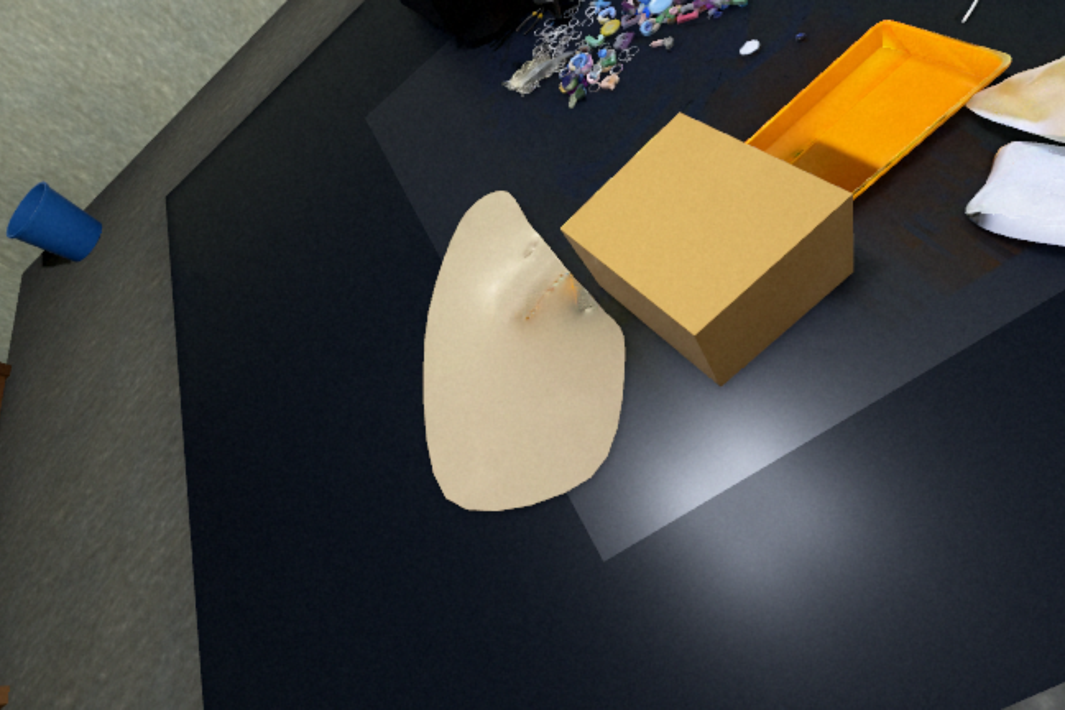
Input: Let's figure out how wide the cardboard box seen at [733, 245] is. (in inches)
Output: 14.5 inches.
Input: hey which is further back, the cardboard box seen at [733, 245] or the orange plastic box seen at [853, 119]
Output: The orange plastic box.
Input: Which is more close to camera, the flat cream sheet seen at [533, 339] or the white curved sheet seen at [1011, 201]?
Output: The white curved sheet.
